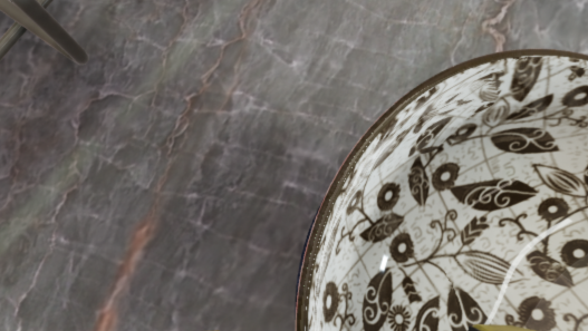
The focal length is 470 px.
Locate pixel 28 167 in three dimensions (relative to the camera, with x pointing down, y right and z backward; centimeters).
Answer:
(0.1, -9.9, -17.9)

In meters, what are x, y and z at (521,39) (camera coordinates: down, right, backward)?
(-0.051, 0.092, -0.187)

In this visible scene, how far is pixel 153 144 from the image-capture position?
18.0 cm

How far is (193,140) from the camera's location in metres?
0.18

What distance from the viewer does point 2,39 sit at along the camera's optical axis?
15.3cm

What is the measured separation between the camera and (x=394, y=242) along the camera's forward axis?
136 mm

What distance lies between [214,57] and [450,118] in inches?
4.05

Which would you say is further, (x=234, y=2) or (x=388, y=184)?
(x=234, y=2)

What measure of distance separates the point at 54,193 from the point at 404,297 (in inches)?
5.17

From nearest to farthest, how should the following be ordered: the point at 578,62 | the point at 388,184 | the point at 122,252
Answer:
the point at 578,62 < the point at 388,184 < the point at 122,252

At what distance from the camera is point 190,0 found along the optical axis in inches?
7.60

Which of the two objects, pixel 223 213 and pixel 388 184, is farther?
pixel 223 213

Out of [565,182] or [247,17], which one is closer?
[565,182]

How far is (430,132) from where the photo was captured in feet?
0.40

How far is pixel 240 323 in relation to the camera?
0.542 feet

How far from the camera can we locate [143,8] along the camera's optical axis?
19.3cm

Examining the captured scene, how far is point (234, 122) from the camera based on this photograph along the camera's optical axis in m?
0.18

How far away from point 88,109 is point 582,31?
0.651ft

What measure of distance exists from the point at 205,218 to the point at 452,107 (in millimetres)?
99

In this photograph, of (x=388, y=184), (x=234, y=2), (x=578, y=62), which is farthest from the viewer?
(x=234, y=2)

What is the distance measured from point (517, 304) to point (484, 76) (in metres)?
0.08

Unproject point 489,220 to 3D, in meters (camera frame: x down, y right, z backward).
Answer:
(0.017, 0.061, -0.143)

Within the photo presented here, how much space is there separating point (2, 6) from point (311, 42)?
105 millimetres
